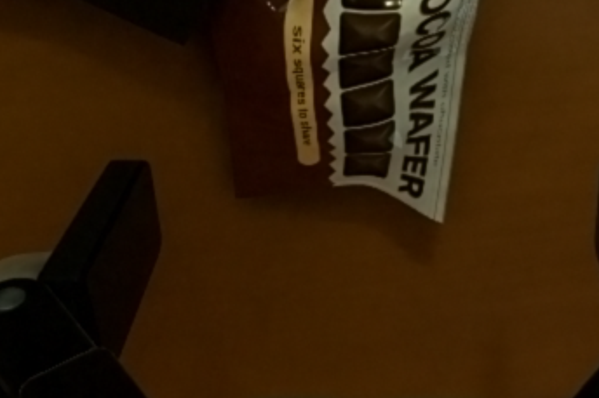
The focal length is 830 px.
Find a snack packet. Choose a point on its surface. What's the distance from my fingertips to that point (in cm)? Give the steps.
Where the fingertips would meet: pixel (375, 163), depth ≈ 17.3 cm
Snack packet: pixel (370, 86), depth ≈ 21.4 cm
Ahead = object depth − fingertip depth = 21.4 − 17.3 = 4.1 cm
Right of the fingertips ≈ -0.2 cm
Down from the fingertips ≈ -1.6 cm
Straight-line distance = √(ahead² + right² + down²) = √(4.1² + (-0.2)² + (-1.6)²) = 4.4 cm
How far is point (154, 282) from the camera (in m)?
0.265
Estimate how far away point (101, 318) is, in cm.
13.1
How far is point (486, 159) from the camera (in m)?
0.279
